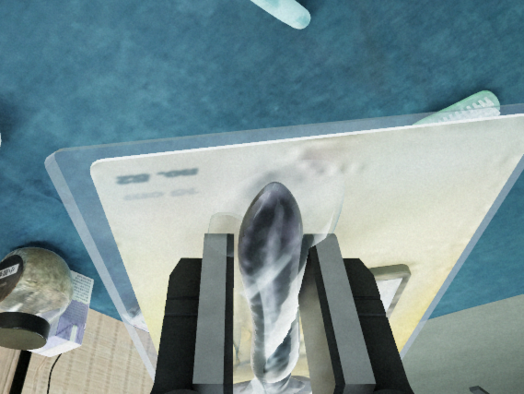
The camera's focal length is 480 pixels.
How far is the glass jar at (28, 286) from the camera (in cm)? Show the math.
True span ≈ 7.5 cm
Edges: (25, 312), (35, 247)
Apparent span = √((35 − 25)² + (312 − 247)²) = 66 px
Distance = focal length × true span / apparent span = 480 × 7.5 / 66 = 54.5 cm
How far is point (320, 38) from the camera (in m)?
0.35
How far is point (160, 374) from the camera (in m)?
0.08
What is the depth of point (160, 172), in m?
0.10
